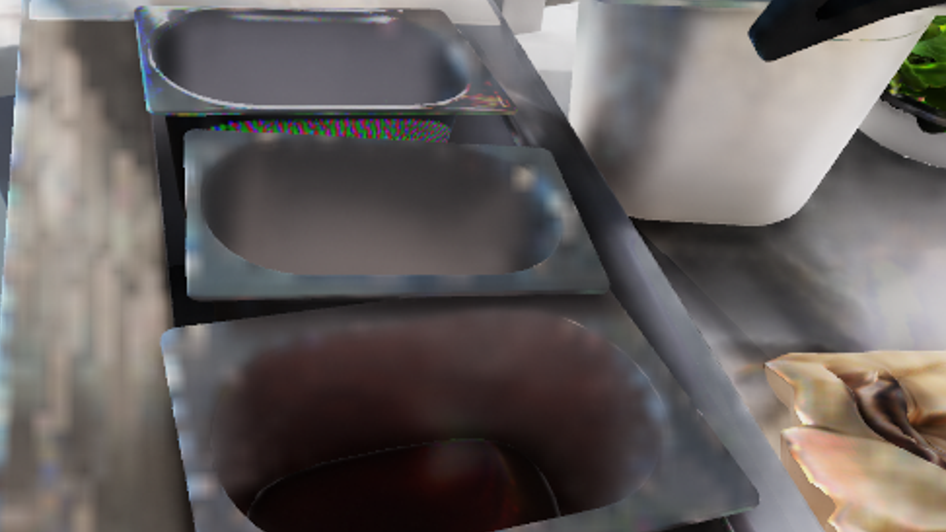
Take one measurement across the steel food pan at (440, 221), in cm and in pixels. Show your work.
True size ≈ 16.1 cm
Edge pixels: (184, 225), (583, 225)
Size in pixels = 583 - 184 = 399 px
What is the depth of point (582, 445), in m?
0.332
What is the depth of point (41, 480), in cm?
24.4
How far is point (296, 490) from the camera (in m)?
0.323
